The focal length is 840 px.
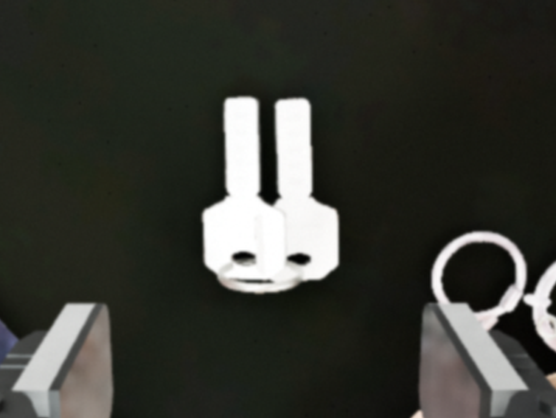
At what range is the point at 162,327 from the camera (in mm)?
204

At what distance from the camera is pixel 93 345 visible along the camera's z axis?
138 mm

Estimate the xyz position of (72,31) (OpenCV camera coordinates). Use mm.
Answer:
(-46, -39, 186)

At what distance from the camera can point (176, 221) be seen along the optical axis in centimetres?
19.7

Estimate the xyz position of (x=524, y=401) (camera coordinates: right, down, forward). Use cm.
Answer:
(3.2, 2.5, 11.0)

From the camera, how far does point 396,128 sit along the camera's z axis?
0.19m

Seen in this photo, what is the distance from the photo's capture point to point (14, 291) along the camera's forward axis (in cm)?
20.0

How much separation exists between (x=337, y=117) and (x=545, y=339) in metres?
0.07

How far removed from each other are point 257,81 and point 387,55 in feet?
0.10

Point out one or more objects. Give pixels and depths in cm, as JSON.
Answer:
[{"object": "silver keys", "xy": [298, 221], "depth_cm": 19.4}]

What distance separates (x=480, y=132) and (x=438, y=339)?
0.07m

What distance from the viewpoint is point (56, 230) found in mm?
197

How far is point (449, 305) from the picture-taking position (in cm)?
14.7

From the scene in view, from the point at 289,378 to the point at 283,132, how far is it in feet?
0.20

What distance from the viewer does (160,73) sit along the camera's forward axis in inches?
7.44
